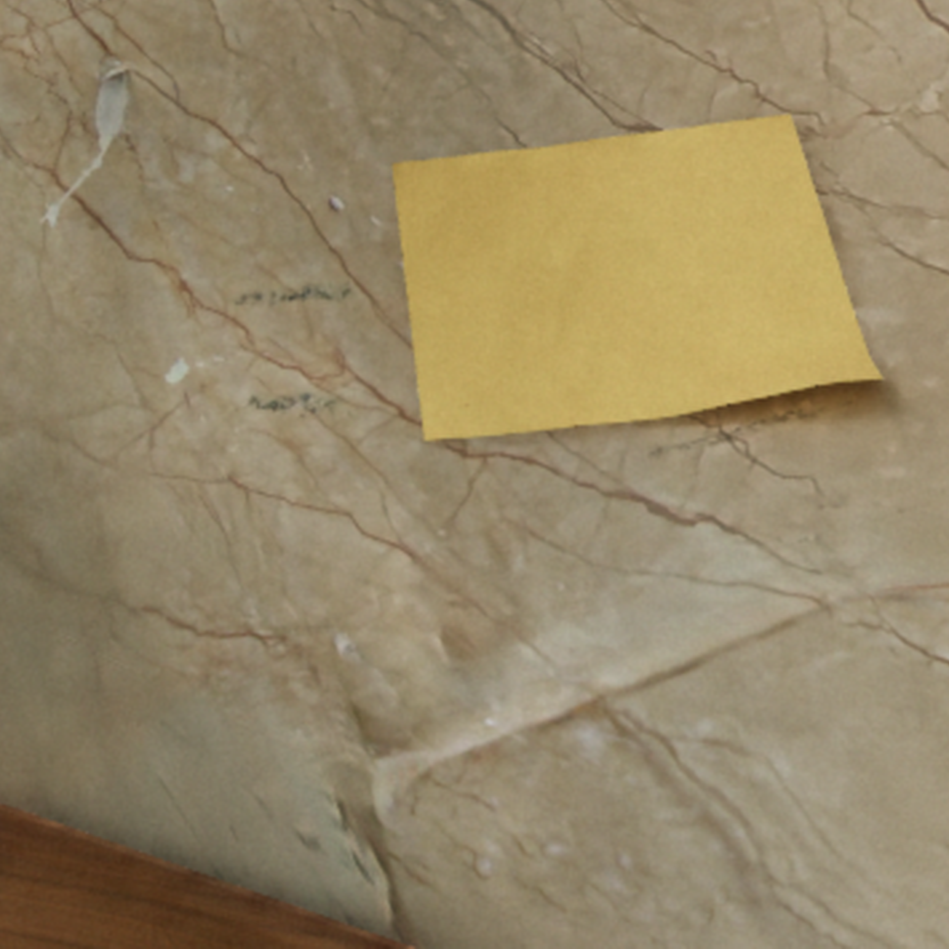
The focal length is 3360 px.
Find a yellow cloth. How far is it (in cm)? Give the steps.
Location: (594, 343)
Opposite edges: (409, 305), (833, 252)
Size in pixels = sqrt((833 - 409)^2 + (305 - 252)^2) = 427 px
Real size ≈ 16.9 cm
Depth = focal length * real size / size in pixels = 3360 * 16.9 / 427 = 133.0 cm
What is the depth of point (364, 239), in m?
1.35
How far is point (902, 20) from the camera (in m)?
1.42
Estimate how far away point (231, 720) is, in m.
1.21
